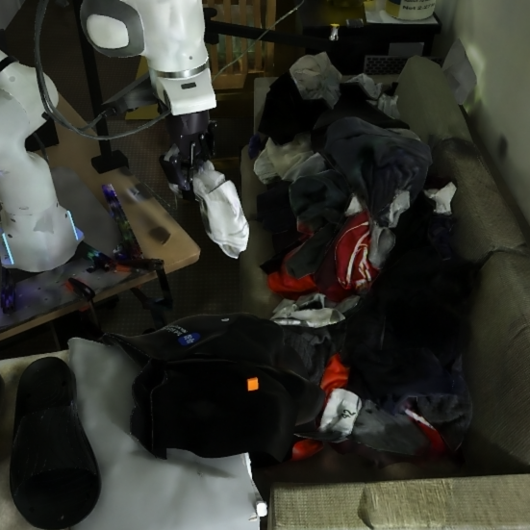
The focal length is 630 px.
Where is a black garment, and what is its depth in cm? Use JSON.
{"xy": [205, 399], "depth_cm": 93.9}
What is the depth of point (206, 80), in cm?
87.9
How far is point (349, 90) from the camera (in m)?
2.412
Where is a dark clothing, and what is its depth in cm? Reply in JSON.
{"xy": [360, 149], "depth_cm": 190.2}
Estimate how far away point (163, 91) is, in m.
0.884
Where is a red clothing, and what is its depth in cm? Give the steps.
Position in the image: (348, 260)
Opposite edges: (329, 299), (371, 234)
Apparent size = sqrt((371 - 329)**2 + (299 - 234)**2) = 77 px
Real size ~ 22.3 cm
Depth = focal length * real size / apparent size = 630 * 22.3 / 77 = 182.5 cm
